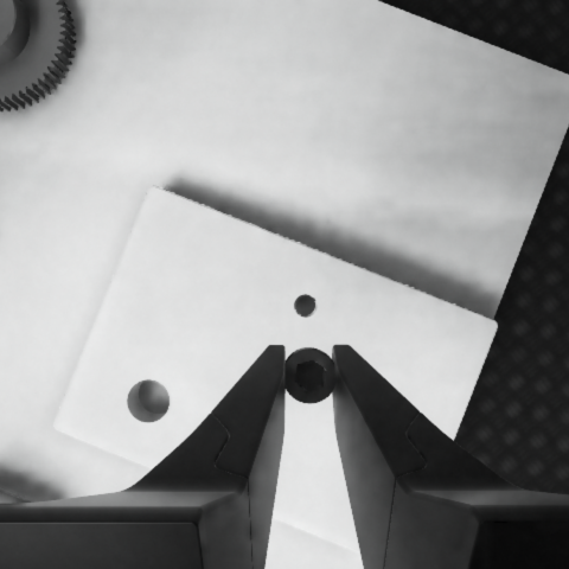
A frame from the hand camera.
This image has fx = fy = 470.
Where's the large grey gear at column 42, row 30 relative to the claw, left or right? From what I can see, left.
Going 20 centimeters along the direction the fingers point: short of the large grey gear at column 42, row 30 still? No.
